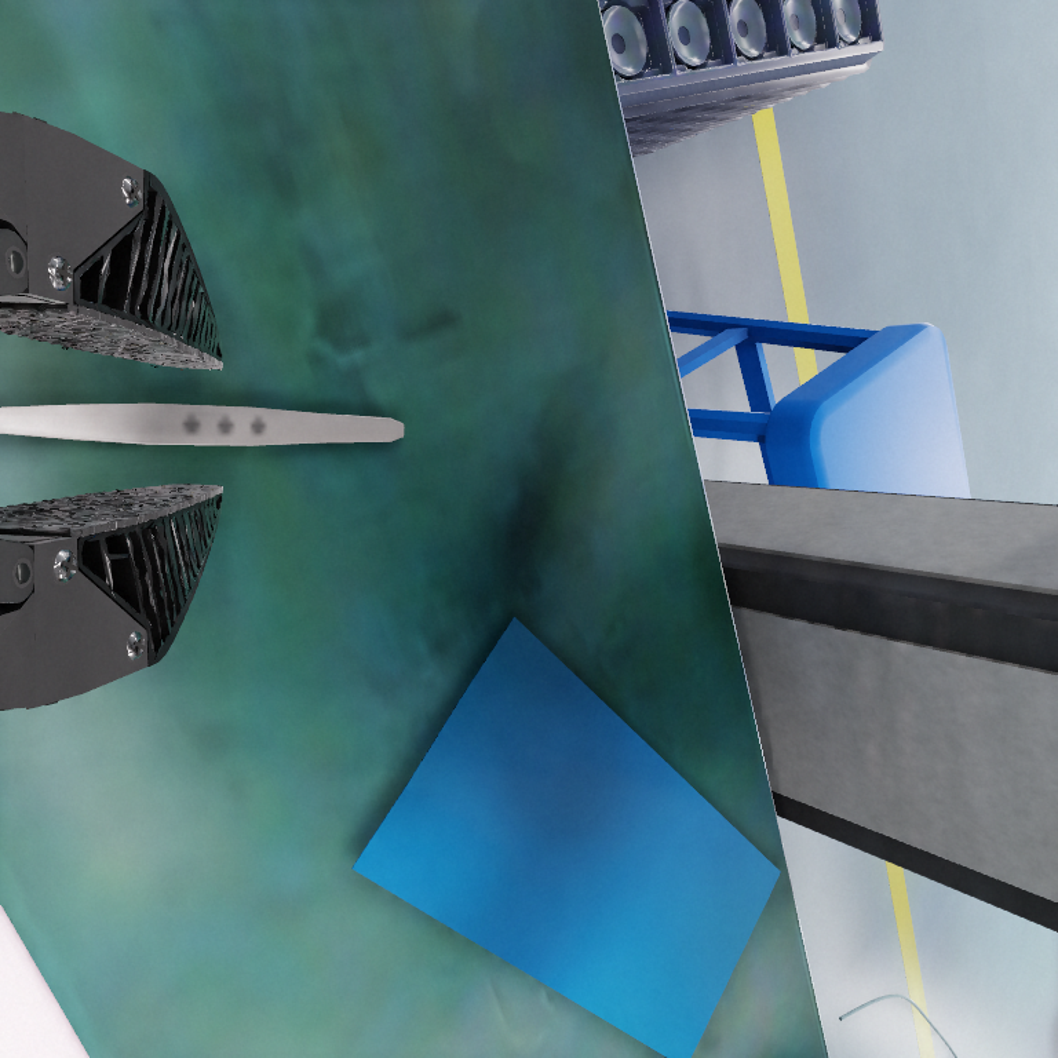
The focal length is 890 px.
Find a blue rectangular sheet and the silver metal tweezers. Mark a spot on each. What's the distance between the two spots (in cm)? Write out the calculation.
Blue rectangular sheet: pixel (540, 773), depth ~ 28.4 cm
Silver metal tweezers: pixel (143, 430), depth ~ 19.8 cm
Difference across the image ~ 13.4 cm
Depth difference = 28.4 - 19.8 = 8.6 cm
Distance = sqrt(difference across the image**2 + depth difference**2) = sqrt(13.4**2 + 8.6**2) = 15.9 cm
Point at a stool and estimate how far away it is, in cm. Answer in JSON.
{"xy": [806, 438], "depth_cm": 84.8}
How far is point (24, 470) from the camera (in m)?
0.189
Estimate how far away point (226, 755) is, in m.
0.222
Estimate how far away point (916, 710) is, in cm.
35.2
